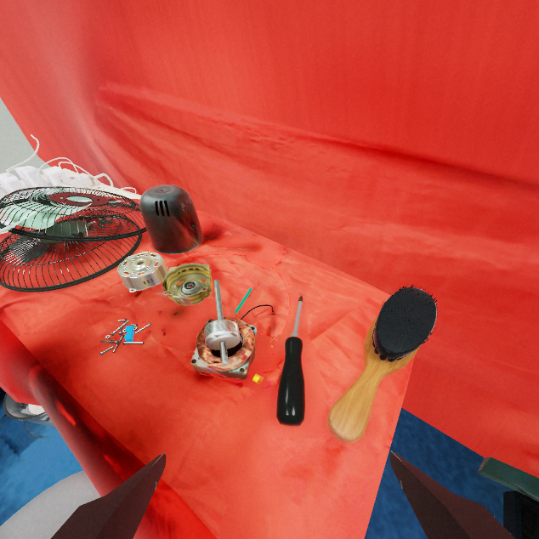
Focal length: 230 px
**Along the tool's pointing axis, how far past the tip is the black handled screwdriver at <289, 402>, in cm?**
Around 12.9 centimeters.

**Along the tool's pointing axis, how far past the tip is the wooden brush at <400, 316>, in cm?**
Around 19.0 centimeters.

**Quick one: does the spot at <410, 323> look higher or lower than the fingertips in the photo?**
Higher.

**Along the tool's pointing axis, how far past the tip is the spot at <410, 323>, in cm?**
Around 18.2 centimeters.

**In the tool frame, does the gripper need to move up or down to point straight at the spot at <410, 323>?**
Up.

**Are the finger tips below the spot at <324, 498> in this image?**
No.

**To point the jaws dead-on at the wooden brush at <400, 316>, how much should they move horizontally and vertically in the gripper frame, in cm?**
17.0 centimeters to the right / 3.8 centimeters up.

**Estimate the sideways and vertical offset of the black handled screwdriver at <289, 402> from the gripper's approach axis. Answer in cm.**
1.8 centimeters to the right / 4.7 centimeters down.

